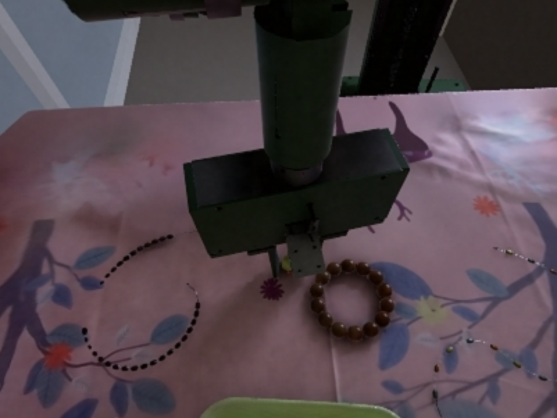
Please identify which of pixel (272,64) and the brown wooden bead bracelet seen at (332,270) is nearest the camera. Pixel (272,64).
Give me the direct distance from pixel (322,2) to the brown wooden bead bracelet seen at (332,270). Around 0.271 m.
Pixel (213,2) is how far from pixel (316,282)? Around 0.290 m.
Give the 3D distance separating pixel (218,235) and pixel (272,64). Around 0.130 m.
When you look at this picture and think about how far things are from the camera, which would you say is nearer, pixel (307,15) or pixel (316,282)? Pixel (307,15).
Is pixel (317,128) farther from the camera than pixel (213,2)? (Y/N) Y.
